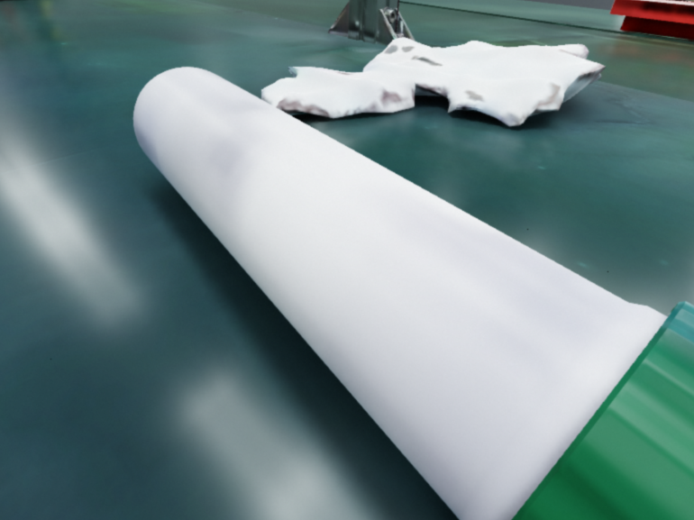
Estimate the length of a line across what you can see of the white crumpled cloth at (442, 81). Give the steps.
Physical span: about 18.6 cm
Endpoints: (293, 76), (584, 86)
Span in pixels = sqrt((584 - 293)^2 + (86 - 76)^2) = 291 px
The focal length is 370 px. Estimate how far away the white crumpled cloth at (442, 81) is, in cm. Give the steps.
Depth = focal length * physical span / span in pixels = 370 * 18.6 / 291 = 23.6 cm
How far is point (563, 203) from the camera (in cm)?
15.7
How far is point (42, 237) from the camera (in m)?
0.122
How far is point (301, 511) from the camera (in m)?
0.066
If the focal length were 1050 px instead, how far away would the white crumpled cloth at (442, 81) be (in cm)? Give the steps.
Depth = focal length * physical span / span in pixels = 1050 * 18.6 / 291 = 67.1 cm
